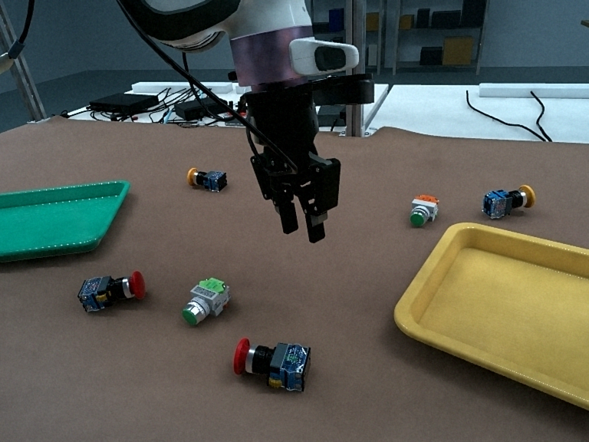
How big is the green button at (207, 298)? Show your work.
True size ~ 6.7 cm
Opposite edges: (186, 320), (224, 282)
Apparent size = sqrt((224 - 186)**2 + (320 - 282)**2) = 54 px
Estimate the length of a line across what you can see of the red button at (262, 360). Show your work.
True size ~ 7.9 cm
Opposite edges: (234, 356), (309, 369)
Apparent size = sqrt((309 - 234)**2 + (369 - 356)**2) = 76 px
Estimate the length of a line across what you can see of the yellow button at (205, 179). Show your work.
True size ~ 8.4 cm
Opposite edges: (187, 177), (226, 182)
Apparent size = sqrt((226 - 187)**2 + (182 - 177)**2) = 39 px
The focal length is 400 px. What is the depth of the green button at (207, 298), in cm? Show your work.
Depth = focal length * true size / apparent size = 400 * 6.7 / 54 = 49.6 cm
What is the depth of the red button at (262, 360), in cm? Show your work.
Depth = focal length * true size / apparent size = 400 * 7.9 / 76 = 41.6 cm
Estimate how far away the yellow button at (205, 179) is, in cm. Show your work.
Depth = focal length * true size / apparent size = 400 * 8.4 / 39 = 86.2 cm
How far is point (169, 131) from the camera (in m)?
1.243
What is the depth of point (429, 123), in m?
1.169
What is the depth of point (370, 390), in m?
0.415
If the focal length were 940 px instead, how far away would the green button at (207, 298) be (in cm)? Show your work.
Depth = focal length * true size / apparent size = 940 * 6.7 / 54 = 116.6 cm
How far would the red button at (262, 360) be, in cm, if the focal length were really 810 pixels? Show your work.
Depth = focal length * true size / apparent size = 810 * 7.9 / 76 = 84.2 cm
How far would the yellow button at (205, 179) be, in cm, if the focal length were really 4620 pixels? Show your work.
Depth = focal length * true size / apparent size = 4620 * 8.4 / 39 = 995.1 cm
